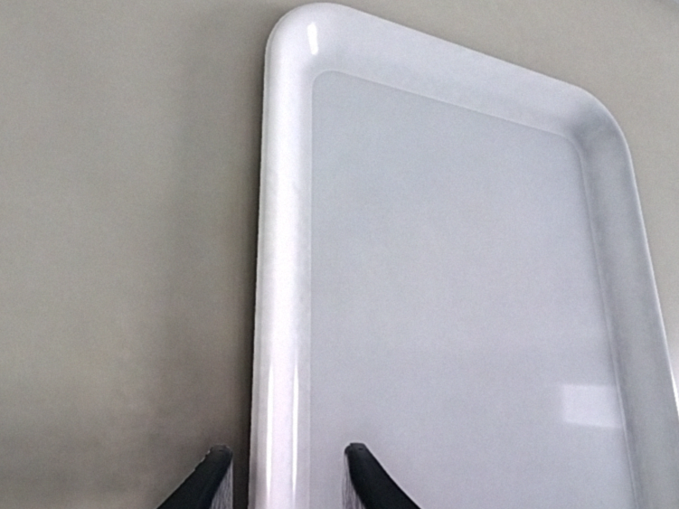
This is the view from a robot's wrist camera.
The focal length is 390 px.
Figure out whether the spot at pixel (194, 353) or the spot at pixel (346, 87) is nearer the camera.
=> The spot at pixel (194, 353)
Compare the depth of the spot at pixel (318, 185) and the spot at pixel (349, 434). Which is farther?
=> The spot at pixel (318, 185)
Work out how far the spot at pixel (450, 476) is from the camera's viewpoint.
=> 14.0 centimeters
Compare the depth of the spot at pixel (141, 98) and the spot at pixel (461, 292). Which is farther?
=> The spot at pixel (461, 292)
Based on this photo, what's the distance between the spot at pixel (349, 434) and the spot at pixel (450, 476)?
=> 4.3 centimeters
